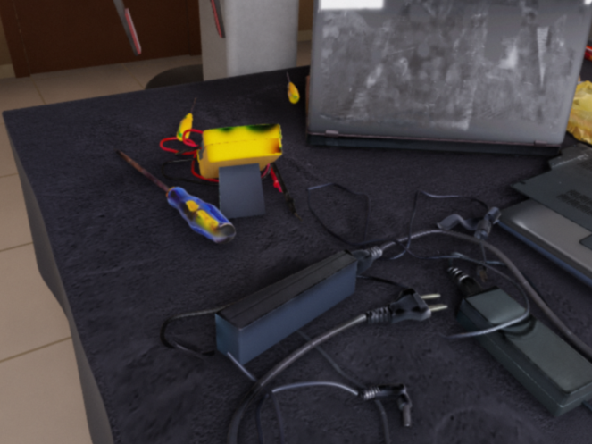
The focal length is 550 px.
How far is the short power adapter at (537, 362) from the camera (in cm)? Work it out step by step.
Physical size ≈ 5.0 cm
Opposite edges: (519, 381), (561, 338)
Apparent size = √((561 - 519)² + (381 - 338)²) = 60 px
Distance = focal length × physical size / apparent size = 550 × 5.0 / 60 = 45.8 cm
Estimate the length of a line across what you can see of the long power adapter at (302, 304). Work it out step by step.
Physical size ≈ 4.3 cm
Opposite edges: (285, 278), (312, 319)
Apparent size = √((312 - 285)² + (319 - 278)²) = 49 px
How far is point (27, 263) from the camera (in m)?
1.628
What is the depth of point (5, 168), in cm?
204.3
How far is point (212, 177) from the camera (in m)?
0.641
